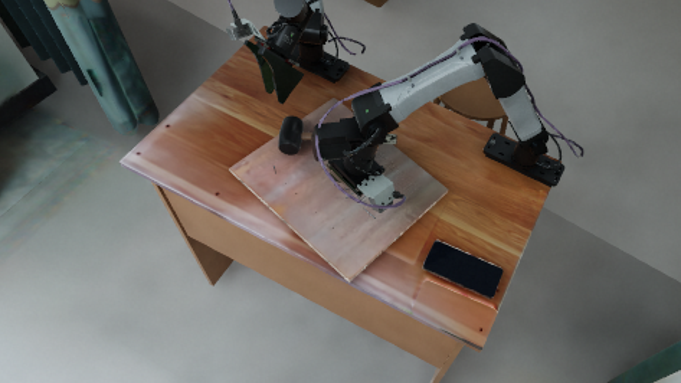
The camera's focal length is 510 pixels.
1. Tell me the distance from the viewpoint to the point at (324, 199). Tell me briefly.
Roughly 1.18 meters from the viewpoint.
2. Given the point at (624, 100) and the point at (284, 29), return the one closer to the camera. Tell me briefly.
Pretty sure it's the point at (284, 29).
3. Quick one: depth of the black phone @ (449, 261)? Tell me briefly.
I'd say 1.08 meters.
